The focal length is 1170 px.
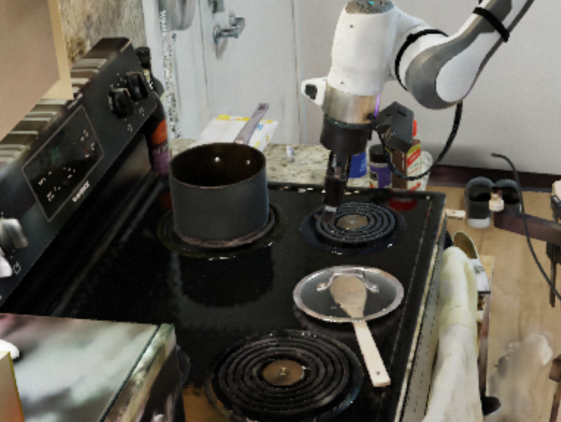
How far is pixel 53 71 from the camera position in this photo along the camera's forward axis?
52.82 inches

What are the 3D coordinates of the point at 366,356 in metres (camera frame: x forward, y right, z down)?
(1.749, 0.128, 0.215)

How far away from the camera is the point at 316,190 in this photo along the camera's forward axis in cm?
222.9

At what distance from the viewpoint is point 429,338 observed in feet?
6.607

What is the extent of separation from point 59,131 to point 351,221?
548 mm

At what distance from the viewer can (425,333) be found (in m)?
1.937

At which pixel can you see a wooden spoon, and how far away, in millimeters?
(378, 363), 1731 millimeters

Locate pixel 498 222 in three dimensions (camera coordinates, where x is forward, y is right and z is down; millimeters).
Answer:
(1562, 290, 16)

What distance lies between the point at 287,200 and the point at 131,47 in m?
0.406

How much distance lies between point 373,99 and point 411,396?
0.455 meters

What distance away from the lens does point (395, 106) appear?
1830 millimetres

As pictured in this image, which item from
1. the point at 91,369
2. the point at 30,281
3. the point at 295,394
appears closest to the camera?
the point at 91,369

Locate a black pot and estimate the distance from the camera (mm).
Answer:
[238, 193], 2023 mm

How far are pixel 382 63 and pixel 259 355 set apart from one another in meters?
0.472

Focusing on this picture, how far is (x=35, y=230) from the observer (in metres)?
1.782

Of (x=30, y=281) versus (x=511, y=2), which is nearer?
(x=511, y=2)

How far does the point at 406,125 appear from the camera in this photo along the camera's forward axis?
5.853 ft

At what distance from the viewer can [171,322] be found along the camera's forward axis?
1.878 m

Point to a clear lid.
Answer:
(354, 284)

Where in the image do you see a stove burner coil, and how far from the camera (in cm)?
(281, 387), 170.7 cm
